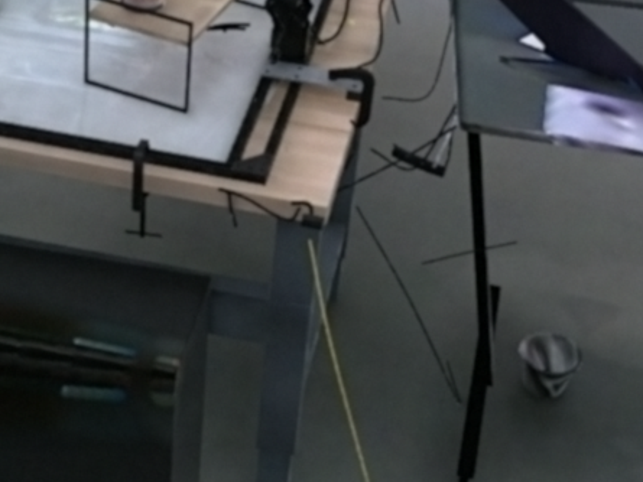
Operator: Work out which of the surface at (492, 420) and the black box at (93, 468) is closer to the camera.
Robot: The black box at (93, 468).
Operator: Range to the surface at (551, 318)? [feet]
Robot: Roughly 11.1ft.
Operator: what is distance of the surface at (178, 173) to the camera
[feet]
Robot: Roughly 7.8ft.
Operator: Depth of the surface at (285, 35) from the viewer? [feet]
Robot: Roughly 8.5ft.
